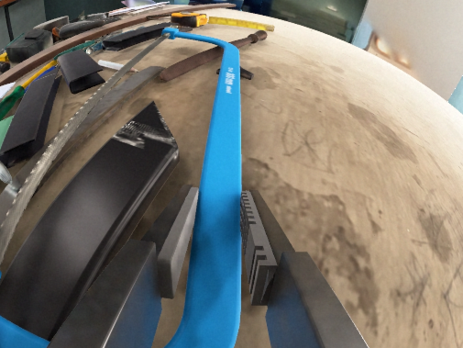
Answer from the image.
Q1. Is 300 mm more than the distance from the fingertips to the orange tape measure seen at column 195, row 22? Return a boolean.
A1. False

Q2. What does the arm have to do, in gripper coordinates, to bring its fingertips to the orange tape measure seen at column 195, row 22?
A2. Left: 57 mm; up: 256 mm; forward: 359 mm

